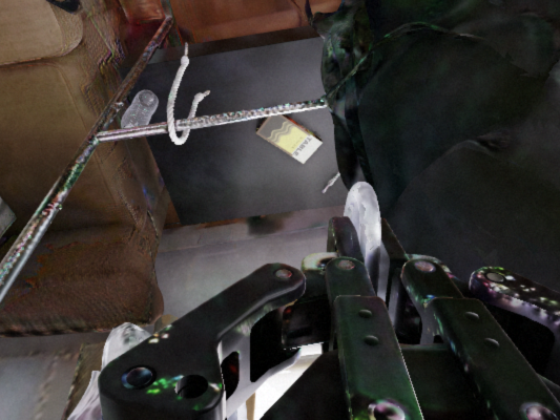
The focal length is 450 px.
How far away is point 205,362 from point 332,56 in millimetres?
833

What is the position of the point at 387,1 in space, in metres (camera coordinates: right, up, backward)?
(0.203, 0.394, -0.836)

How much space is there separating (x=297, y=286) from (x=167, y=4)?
149.2 cm

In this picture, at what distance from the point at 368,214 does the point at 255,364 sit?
2.35 inches

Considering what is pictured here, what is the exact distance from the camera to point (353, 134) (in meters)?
0.731

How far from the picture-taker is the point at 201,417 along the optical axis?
0.078m

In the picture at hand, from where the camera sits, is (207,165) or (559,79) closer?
(559,79)

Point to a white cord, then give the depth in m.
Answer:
[170, 114], 0.823 m

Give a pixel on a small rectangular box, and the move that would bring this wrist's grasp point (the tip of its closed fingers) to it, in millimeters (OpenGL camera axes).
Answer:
(285, 135), offset (-14, 228, -1126)

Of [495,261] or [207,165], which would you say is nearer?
[495,261]

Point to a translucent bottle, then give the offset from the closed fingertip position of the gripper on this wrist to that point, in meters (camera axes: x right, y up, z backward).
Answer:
(142, 109), offset (-0.380, 0.268, -0.975)

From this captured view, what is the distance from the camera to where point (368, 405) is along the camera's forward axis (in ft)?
0.240

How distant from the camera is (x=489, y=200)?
1.371ft

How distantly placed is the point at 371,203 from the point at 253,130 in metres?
1.188

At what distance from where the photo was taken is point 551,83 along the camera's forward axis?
0.379 meters

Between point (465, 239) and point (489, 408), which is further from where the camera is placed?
point (465, 239)

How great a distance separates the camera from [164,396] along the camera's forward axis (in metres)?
0.080

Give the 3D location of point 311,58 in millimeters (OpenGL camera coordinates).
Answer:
(83, 400, -1172)

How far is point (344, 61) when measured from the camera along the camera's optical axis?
2.669ft

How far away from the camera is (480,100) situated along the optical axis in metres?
0.497
